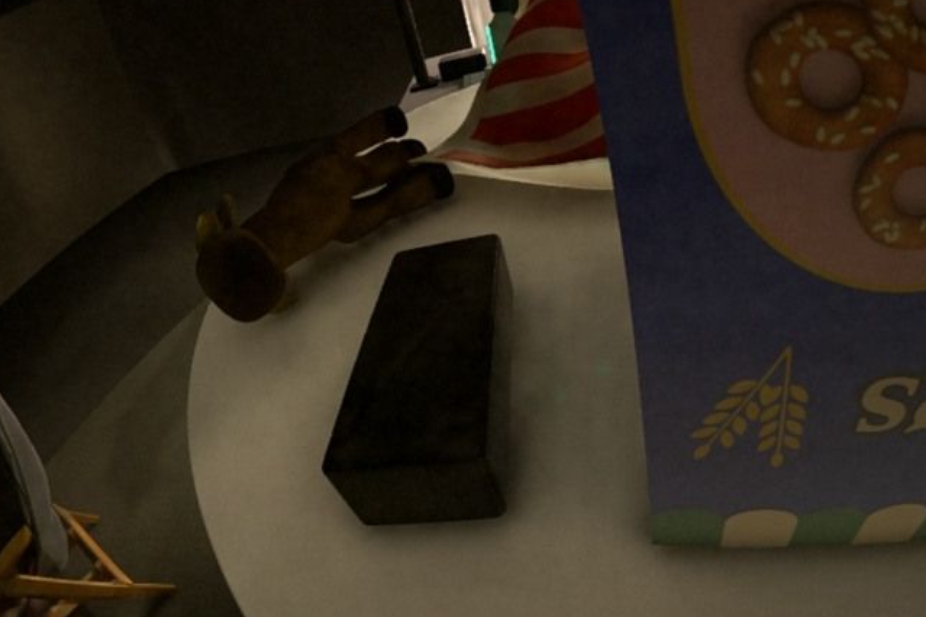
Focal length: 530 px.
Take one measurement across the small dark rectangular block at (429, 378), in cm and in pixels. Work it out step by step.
Actual span ≈ 5.7 cm
Endpoints: (349, 377), (511, 381)
Span in the image = √((511 − 349)² + (381 − 377)²) = 162 px
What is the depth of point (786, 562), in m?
0.123
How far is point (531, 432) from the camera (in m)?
0.179
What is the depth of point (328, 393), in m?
0.216
